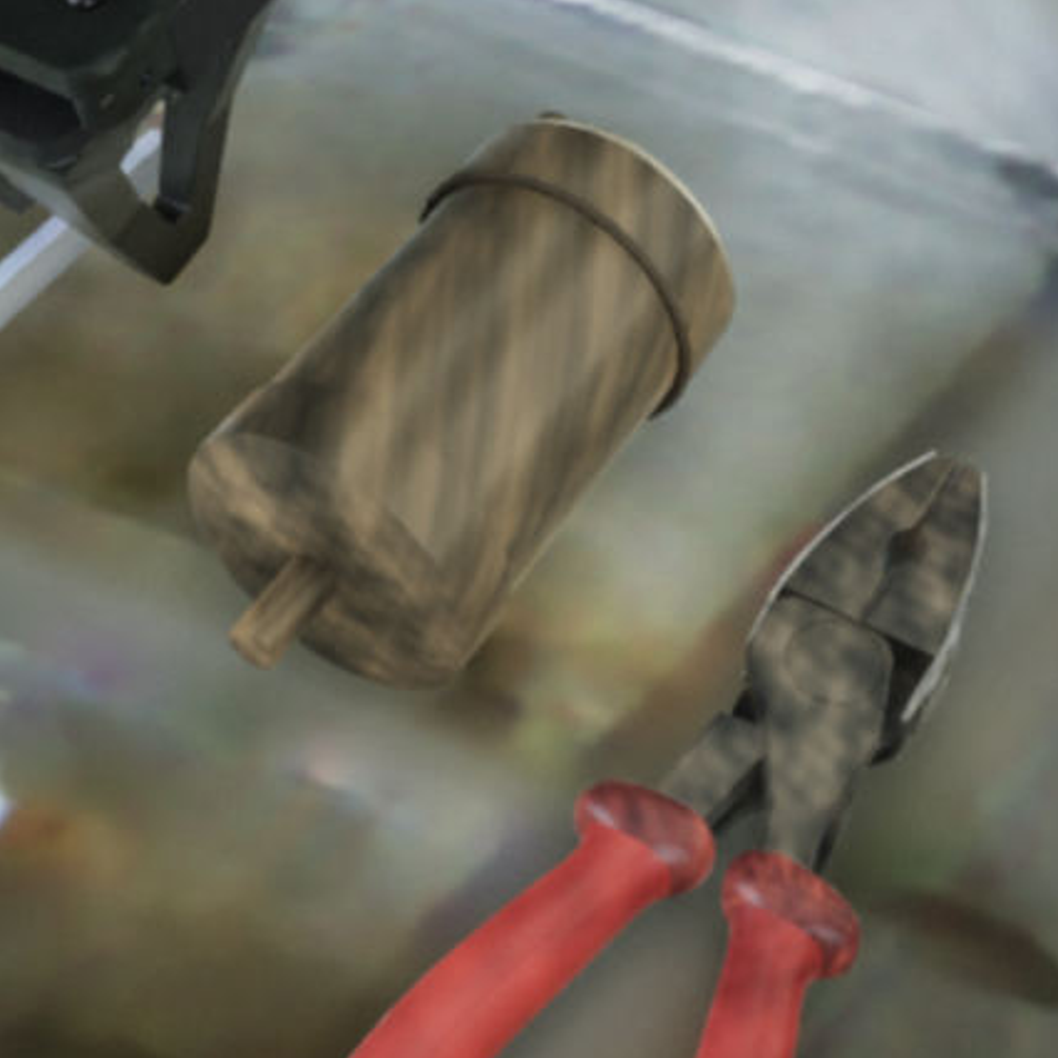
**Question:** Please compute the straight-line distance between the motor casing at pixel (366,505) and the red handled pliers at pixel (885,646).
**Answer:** 0.084 meters

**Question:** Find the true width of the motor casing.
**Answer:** 0.048 meters

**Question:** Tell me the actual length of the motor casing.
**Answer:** 0.104 meters

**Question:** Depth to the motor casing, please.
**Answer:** 0.310 meters

